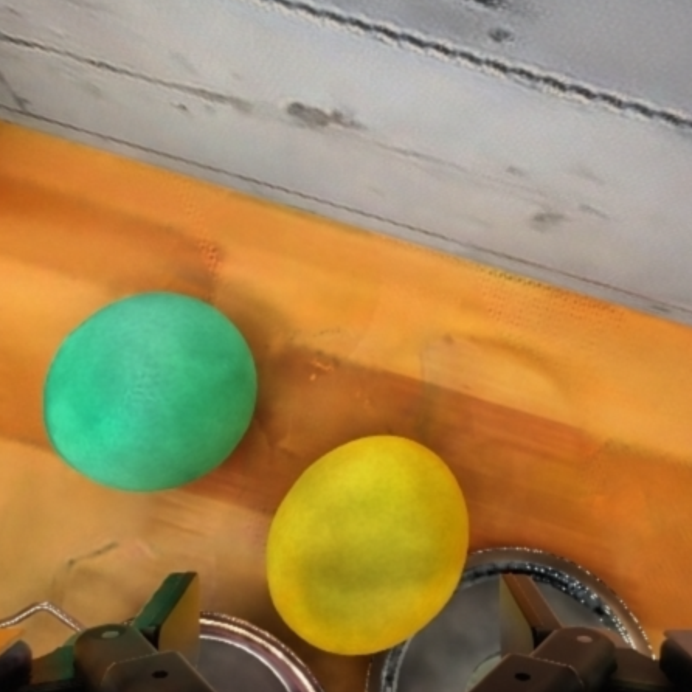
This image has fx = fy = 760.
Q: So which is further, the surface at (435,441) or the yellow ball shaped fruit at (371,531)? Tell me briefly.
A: That's the surface at (435,441).
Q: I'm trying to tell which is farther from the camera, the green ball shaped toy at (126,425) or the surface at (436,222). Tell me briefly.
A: The more distant is the surface at (436,222).
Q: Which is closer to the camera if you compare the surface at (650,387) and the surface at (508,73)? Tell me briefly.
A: The surface at (508,73) is closer to the camera.
